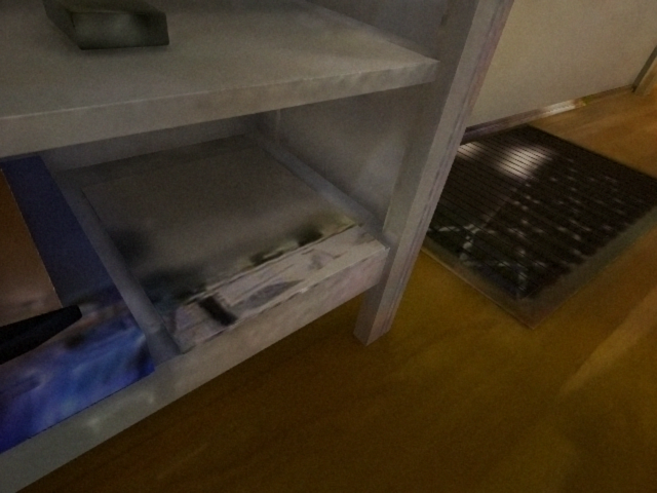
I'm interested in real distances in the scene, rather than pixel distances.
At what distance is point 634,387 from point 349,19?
0.604 meters

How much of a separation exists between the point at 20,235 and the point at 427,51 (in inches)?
13.28

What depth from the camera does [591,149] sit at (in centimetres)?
120.3

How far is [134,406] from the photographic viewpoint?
28.9cm

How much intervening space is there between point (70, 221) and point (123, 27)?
0.171 meters

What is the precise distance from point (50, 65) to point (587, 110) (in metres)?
1.822

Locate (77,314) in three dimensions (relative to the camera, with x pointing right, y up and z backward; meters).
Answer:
(-0.142, -0.039, -0.218)

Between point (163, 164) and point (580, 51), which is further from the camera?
point (580, 51)

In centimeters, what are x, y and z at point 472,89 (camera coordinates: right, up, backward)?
(12.3, 13.3, -32.7)

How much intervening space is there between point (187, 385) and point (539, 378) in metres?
0.459

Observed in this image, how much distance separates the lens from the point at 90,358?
0.227m

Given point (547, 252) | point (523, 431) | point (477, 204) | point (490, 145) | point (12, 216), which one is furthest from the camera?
point (490, 145)

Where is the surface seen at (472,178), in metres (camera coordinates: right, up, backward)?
(0.356, 0.169, -0.949)

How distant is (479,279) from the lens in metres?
0.655

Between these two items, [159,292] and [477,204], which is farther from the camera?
[477,204]

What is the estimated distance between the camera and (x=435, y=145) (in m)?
0.338

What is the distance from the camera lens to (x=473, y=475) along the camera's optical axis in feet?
1.371

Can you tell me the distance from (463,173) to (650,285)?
0.442 metres

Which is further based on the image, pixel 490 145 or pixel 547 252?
pixel 490 145

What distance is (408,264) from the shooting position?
455 mm

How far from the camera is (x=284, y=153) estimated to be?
0.546 metres

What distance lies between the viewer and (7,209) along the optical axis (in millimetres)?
285

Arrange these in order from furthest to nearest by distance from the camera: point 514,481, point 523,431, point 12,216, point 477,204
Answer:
1. point 477,204
2. point 523,431
3. point 514,481
4. point 12,216
